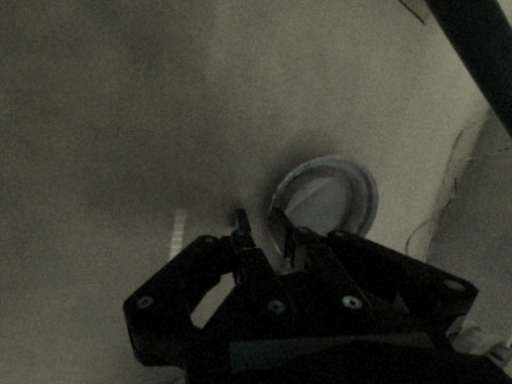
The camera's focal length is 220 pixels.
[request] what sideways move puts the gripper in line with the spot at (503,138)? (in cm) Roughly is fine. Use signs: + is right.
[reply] 34
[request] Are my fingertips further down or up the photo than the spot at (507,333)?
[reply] up
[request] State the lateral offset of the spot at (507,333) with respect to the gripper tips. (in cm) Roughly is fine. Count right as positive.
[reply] 32
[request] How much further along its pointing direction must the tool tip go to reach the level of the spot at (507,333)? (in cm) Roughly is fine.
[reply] 2
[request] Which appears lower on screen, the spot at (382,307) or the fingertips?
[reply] the spot at (382,307)
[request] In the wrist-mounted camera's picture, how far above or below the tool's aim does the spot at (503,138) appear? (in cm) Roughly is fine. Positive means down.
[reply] -5
